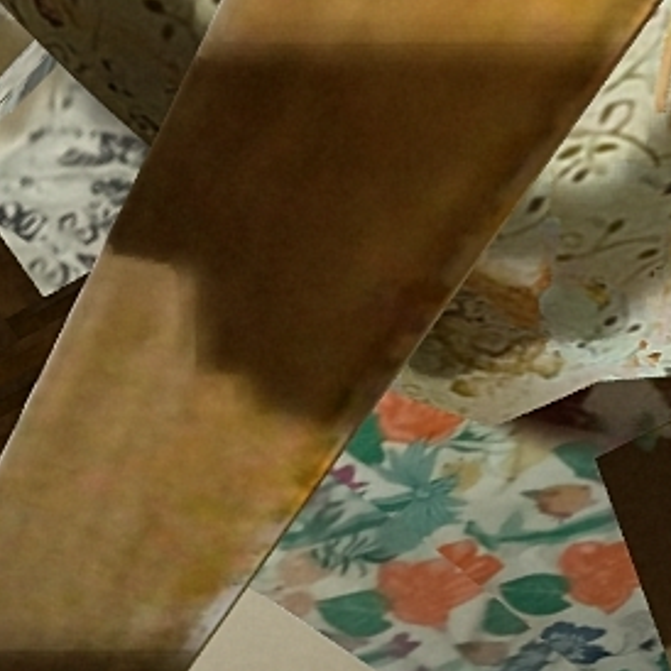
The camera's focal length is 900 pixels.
[request] Which is the closer of the two, point <378, 344> or point <15, 591>? Reply in plain English.
[reply] I'd say point <378, 344>.
[request] How far back is point <13, 468> relative to point <444, 57>, as seen by the camera? Reply in plain English.
[reply] Roughly 3cm.
[request] Which sits closer to the camera, point <483, 47> or point <260, 380>, in this frame? Reply in plain English.
[reply] It looks like point <483, 47> is nearer.
[request] How far into the scene is point <251, 20>, counting from the camera? Reply in plain English.
[reply] Maybe 8cm.
[request] What is the Euclidean distance between point <15, 591> and point <260, 380>? Reply in plain English.
[reply] Roughly 5cm.
[request] Point <378, 344> is how far from point <444, 57>? Reply in plain English.
[reply] My estimate is 3cm.
